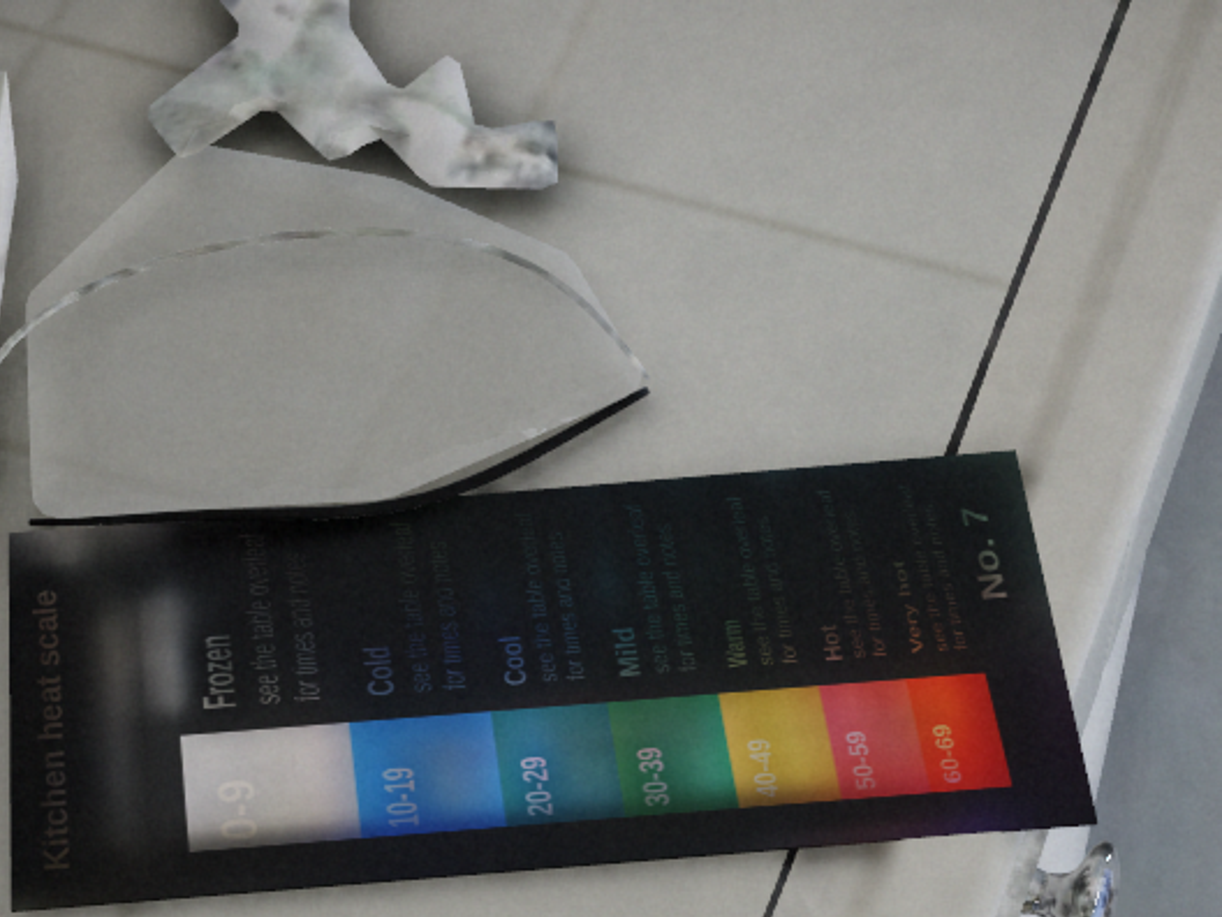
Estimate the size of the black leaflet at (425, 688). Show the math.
Real span ≈ 20.9 cm
Edges: (9, 722), (1057, 637)
Span in the image = √((1057 - 9)² + (722 - 637)²) = 1051 px
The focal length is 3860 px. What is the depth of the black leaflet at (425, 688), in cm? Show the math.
Distance = focal length × real span / span in the image = 3860 × 20.9 / 1051 = 76.8 cm
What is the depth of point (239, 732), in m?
0.758
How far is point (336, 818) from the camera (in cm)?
74.5
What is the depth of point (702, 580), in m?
0.783
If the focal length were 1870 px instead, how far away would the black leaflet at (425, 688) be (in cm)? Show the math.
Distance = focal length × real span / span in the image = 1870 × 20.9 / 1051 = 37.2 cm
